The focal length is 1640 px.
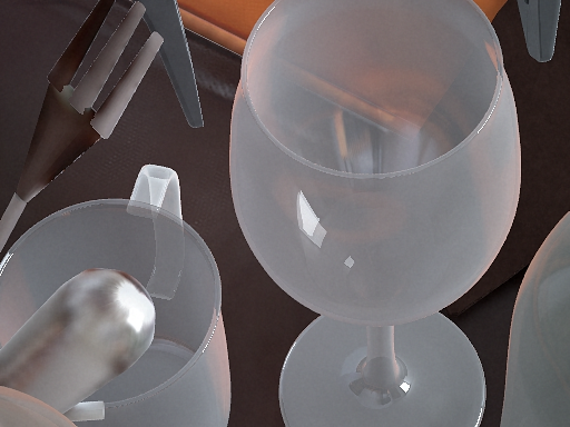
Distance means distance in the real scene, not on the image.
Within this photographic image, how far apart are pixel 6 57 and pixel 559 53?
218 millimetres

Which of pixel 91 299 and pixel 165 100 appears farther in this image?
pixel 165 100

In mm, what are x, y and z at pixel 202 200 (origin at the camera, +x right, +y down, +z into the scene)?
(-31, -5, 615)

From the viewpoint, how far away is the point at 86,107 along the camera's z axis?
357 millimetres

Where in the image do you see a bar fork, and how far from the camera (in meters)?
(72, 130), 0.361 meters

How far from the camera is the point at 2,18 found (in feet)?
2.18

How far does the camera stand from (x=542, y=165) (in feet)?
1.98

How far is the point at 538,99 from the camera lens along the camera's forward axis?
0.62 m

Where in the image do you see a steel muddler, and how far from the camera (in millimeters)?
[45,365], 381 millimeters

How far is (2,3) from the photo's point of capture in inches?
26.28

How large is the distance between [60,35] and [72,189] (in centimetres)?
7.3

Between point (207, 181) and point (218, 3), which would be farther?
point (218, 3)

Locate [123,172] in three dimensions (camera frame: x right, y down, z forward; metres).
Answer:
(-0.061, -0.015, 0.624)

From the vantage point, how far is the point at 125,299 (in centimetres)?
37.4

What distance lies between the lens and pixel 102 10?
35.1 cm

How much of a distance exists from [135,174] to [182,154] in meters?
0.02

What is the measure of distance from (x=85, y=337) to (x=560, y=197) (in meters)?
0.27

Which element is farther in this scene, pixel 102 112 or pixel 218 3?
pixel 218 3

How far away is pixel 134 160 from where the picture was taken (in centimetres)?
62.6
